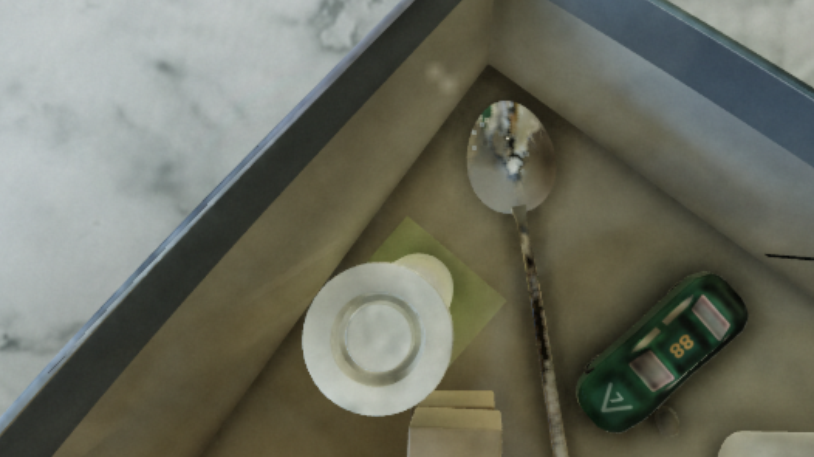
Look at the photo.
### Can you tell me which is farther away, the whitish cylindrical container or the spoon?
The spoon.

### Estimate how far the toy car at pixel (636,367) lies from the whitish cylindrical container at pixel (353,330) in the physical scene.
Looks like 116 millimeters.

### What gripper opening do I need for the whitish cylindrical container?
Around 34 millimeters, I'd say.

